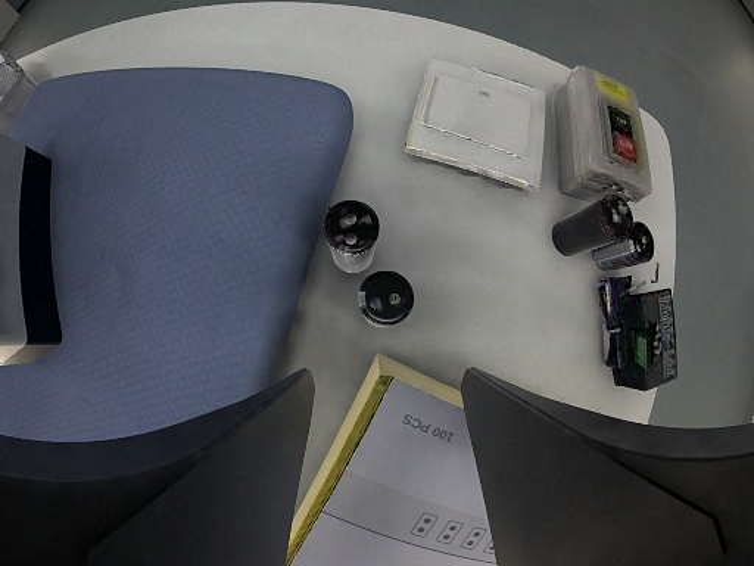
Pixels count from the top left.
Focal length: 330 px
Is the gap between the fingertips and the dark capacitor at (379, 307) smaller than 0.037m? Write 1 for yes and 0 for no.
0
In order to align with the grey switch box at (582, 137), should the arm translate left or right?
right
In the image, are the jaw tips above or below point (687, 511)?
above
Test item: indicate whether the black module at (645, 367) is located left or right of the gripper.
right
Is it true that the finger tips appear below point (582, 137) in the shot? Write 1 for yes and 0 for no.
1
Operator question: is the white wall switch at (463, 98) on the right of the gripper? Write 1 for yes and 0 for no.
1
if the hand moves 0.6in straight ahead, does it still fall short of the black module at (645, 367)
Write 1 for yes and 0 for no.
1
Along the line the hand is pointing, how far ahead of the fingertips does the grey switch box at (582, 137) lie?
about 13.8cm
